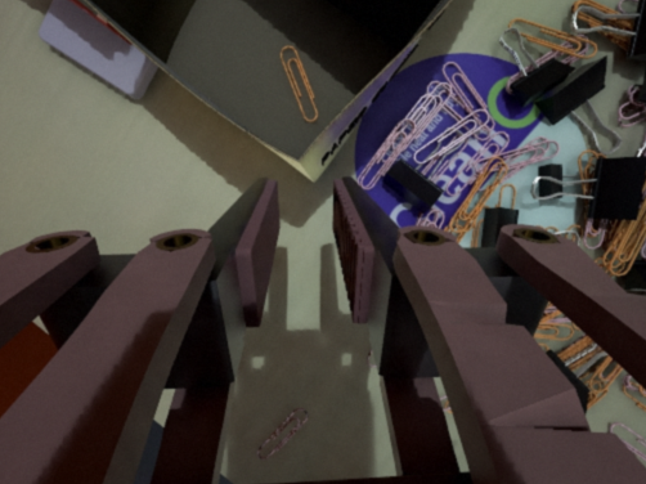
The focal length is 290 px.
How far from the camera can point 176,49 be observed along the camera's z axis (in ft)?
0.591

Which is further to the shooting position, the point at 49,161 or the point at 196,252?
the point at 49,161

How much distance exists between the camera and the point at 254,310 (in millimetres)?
60

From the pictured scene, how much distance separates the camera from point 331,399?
18.9 cm

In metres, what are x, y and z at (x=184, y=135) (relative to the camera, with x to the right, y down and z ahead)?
(-0.090, -0.069, 0.187)

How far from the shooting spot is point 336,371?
187 mm

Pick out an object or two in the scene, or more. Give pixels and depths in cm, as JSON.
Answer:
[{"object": "black binder clip", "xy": [565, 92], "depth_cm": 15.4}]

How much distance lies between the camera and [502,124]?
0.169 meters

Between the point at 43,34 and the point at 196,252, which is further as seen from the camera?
the point at 43,34

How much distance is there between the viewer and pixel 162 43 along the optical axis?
0.174m

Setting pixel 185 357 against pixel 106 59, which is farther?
pixel 106 59

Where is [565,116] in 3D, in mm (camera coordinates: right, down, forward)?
(138, -71, 163)

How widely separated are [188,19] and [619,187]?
0.864ft

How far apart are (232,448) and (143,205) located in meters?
0.176

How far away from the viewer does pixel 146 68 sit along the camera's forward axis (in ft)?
0.583

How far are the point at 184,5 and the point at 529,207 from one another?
0.239 meters

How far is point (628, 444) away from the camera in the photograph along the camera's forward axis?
0.172m
